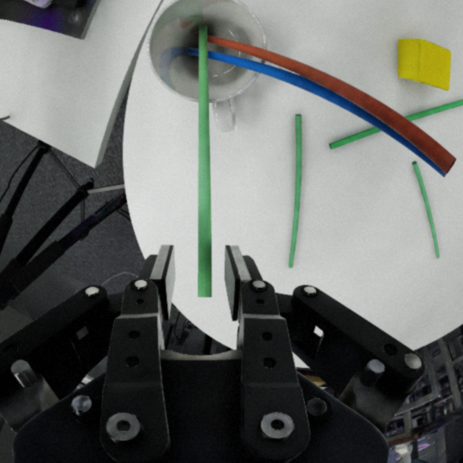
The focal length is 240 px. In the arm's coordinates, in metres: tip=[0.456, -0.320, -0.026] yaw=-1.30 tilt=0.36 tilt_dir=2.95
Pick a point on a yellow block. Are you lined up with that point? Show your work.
Yellow block: at (415, 60)
Spot straight below the gripper: (200, 255)
Error right in the image ≈ 0.203 m
Error up in the image ≈ 0.153 m
Image right, in the arm's axes = (cos(yaw), sin(yaw)) = (cos(-1.30), sin(-1.30)) = (0.267, -0.964)
Image up, in the arm's axes = (-sin(yaw), cos(yaw)) = (0.964, 0.267)
Move = error right * image right + error up * image up = 0.203 * (0.267, -0.964) + 0.153 * (0.964, 0.267) = (0.202, -0.155) m
Goal = tip + move = (0.456, -0.320) + (0.202, -0.155) = (0.658, -0.475) m
Length of the move = sqrt(0.202^2 + (-0.155)^2) = 0.255 m
Lined up (within 0.02 m)? 0.255 >= 0.02, so no
